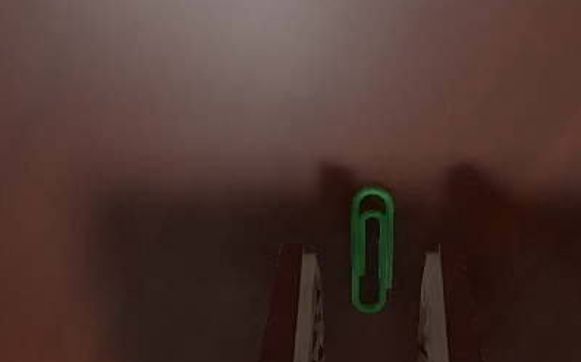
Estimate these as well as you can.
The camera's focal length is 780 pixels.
What distance is there between the green paper clip at (x=357, y=230) and point (x=414, y=119)?

Approx. 24 mm.

How far does the camera sit from the green paper clip at (x=357, y=230)?

Approx. 145 mm.

Along the viewing direction, how far away is point (x=533, y=10)?

Approx. 125 mm.

What depth would a depth sensor at the camera report for point (x=503, y=81)?

Approx. 132 mm.

How far away does point (x=414, y=119) sit from the point where this was shot?

Approx. 136 mm.

Tell me how far into the scene point (x=261, y=200) sits, measured from the camera.

Approx. 147 mm.

